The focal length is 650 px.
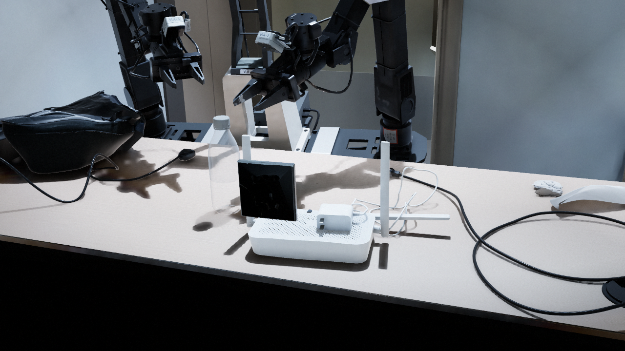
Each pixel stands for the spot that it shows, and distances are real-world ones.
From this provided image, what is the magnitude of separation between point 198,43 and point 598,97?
1.598 metres

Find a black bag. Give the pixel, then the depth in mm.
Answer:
(34, 137), 1361 mm

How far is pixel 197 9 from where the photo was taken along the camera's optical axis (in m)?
2.557

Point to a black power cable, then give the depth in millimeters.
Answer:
(183, 154), 1465 millimeters

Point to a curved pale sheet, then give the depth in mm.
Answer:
(615, 197), 1187 mm

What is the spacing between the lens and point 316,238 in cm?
102.4

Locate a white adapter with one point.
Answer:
[330,221]

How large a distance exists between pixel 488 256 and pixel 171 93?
1.655 m

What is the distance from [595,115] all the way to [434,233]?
1.763 meters

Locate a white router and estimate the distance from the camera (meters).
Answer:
[330, 245], 1.013 meters

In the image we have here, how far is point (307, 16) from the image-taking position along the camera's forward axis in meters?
1.228

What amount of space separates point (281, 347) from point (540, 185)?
2.001ft

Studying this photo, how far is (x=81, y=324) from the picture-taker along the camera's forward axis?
3.787 feet

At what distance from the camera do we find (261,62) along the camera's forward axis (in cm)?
152.2

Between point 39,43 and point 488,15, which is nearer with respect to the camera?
point 39,43

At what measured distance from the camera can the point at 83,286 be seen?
1119 mm

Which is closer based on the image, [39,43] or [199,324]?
[199,324]

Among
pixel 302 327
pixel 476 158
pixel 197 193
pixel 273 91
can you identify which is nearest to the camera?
pixel 302 327

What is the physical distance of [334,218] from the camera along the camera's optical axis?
103.9cm

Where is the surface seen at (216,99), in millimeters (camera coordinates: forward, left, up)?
(2788, 414, 329)

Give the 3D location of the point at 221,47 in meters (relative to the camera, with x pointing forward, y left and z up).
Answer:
(2.784, 0.392, 0.552)

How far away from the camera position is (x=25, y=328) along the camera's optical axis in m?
1.207
